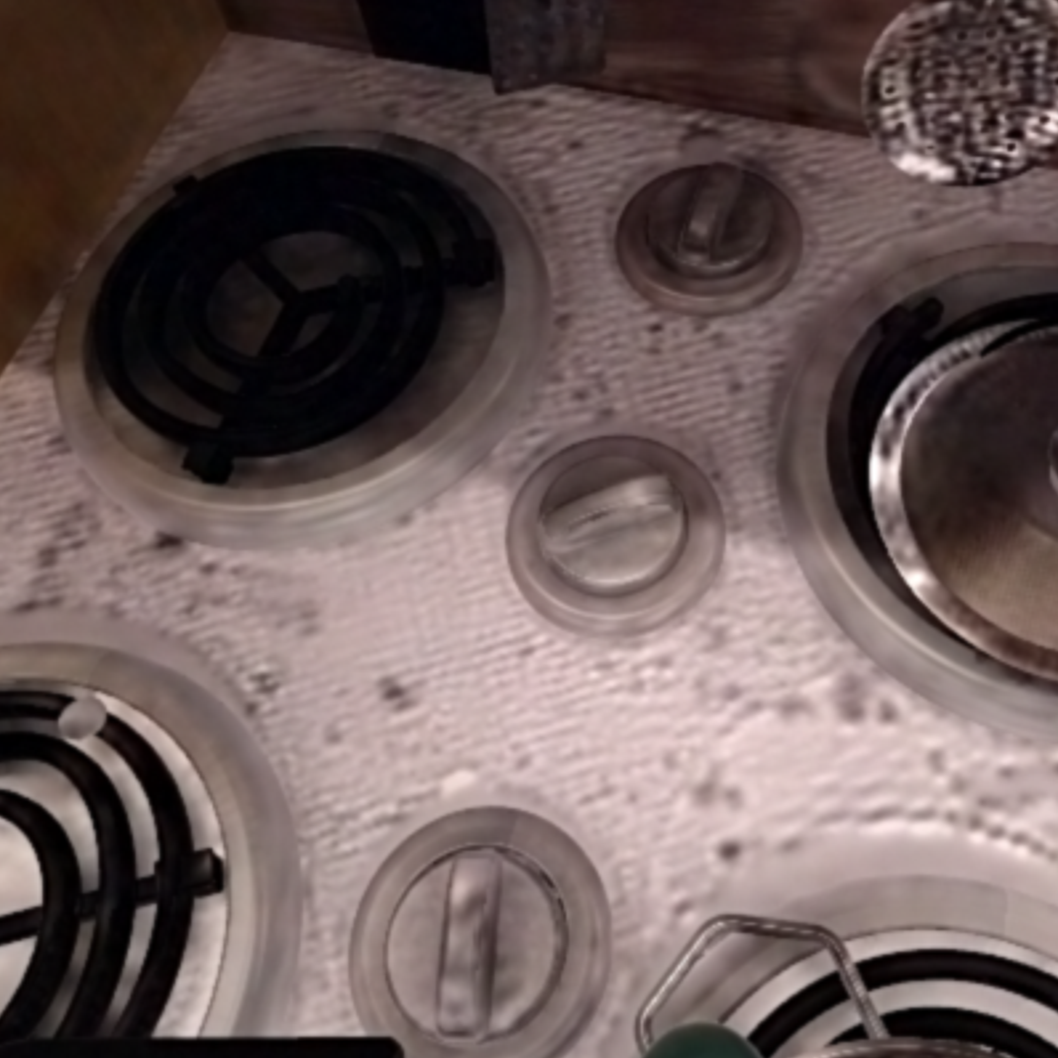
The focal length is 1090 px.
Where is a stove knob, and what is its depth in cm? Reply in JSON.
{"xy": [455, 937], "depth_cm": 20.6}
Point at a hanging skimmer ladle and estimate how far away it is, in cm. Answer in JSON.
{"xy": [990, 152], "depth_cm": 24.5}
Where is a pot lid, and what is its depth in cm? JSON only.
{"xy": [1040, 490], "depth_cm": 24.4}
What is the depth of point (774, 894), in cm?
22.7
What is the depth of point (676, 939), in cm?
22.3
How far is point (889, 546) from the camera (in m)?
0.243
